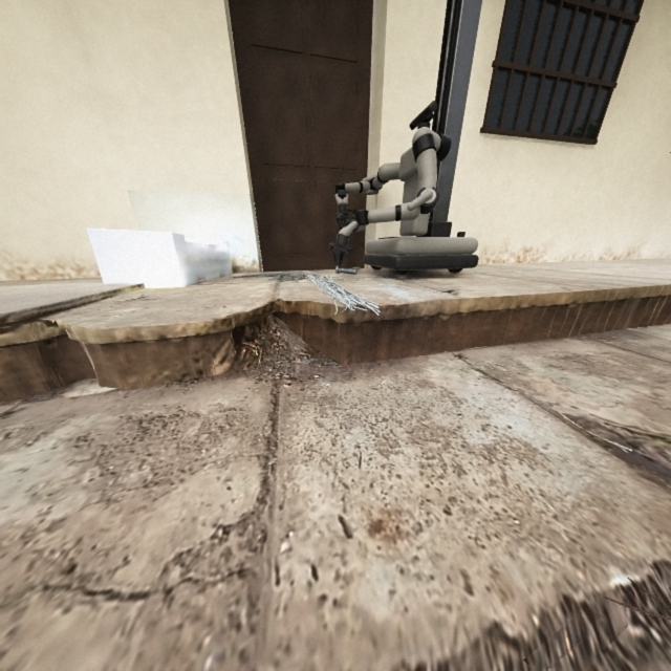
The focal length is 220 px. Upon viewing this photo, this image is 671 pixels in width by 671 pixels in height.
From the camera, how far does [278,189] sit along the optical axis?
166.3 cm

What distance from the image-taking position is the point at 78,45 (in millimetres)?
1082

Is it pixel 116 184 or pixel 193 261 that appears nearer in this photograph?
pixel 193 261

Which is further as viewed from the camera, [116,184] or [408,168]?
[116,184]

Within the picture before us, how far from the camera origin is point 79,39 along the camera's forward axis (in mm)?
1076

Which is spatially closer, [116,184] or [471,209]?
[116,184]

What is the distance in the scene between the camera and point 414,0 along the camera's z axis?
1291 millimetres

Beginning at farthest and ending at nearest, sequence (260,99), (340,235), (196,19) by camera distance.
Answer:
1. (260,99)
2. (196,19)
3. (340,235)

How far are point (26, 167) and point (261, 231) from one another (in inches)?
48.09

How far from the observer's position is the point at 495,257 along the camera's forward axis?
2.030m

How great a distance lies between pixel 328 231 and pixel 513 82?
1626 millimetres

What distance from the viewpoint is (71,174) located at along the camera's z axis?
1236 millimetres

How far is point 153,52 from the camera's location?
114.3cm

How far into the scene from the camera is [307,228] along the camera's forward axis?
180.2 cm

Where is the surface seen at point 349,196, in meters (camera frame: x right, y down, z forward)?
(0.115, -1.131, 1.788)

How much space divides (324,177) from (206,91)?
81.3 centimetres

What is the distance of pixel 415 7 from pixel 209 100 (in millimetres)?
1341

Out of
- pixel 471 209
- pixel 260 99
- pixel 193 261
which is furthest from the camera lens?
pixel 471 209

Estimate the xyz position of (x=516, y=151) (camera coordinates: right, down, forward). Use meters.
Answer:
(1.425, -1.450, 1.730)

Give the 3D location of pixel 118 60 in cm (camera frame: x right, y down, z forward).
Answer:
(-111.1, -141.2, 112.7)

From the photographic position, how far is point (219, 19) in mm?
1152

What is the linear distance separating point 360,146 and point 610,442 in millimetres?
2120

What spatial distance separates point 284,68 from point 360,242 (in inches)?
47.07
